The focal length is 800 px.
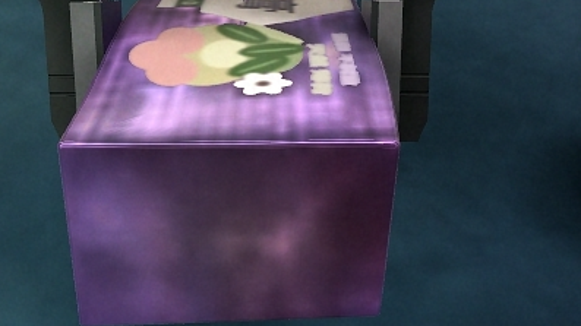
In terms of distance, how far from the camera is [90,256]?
140mm

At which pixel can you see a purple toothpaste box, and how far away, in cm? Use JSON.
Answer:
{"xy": [280, 98], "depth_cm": 14.3}

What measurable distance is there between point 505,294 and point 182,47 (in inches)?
4.85

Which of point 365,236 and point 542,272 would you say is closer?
point 365,236

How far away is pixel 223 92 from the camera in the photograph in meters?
0.146

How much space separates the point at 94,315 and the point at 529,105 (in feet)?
0.609

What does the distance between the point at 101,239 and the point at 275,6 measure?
0.253 ft

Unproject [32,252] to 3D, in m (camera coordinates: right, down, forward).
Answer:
(-0.078, 0.027, 0.238)

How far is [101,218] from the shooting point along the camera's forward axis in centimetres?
13.7

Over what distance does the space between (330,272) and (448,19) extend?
191mm

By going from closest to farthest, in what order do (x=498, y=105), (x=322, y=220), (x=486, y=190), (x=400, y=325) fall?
(x=322, y=220)
(x=400, y=325)
(x=486, y=190)
(x=498, y=105)

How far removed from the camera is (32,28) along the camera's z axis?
305 millimetres

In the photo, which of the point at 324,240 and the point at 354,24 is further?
the point at 354,24

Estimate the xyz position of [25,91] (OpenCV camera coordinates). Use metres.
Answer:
(-0.095, -0.026, 0.283)

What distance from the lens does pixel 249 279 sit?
0.144 meters

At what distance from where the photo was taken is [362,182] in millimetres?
131

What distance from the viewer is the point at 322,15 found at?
18.3 centimetres

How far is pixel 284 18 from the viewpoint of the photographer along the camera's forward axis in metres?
0.181
